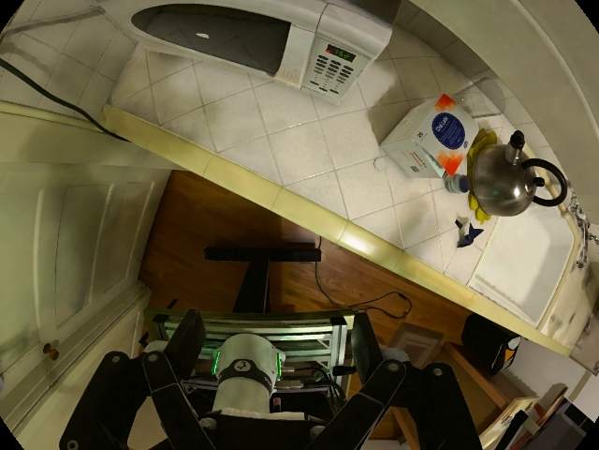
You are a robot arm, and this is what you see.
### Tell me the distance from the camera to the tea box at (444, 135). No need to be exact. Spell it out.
thirty-five centimetres

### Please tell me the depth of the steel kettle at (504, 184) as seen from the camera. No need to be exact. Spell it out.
forty-one centimetres

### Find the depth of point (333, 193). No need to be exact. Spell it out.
forty-nine centimetres

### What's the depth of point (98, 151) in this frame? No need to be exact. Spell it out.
forty-eight centimetres

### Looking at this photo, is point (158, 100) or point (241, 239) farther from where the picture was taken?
point (241, 239)

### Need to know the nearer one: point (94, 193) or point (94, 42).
point (94, 42)

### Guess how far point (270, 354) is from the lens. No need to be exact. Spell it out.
fifty-two centimetres

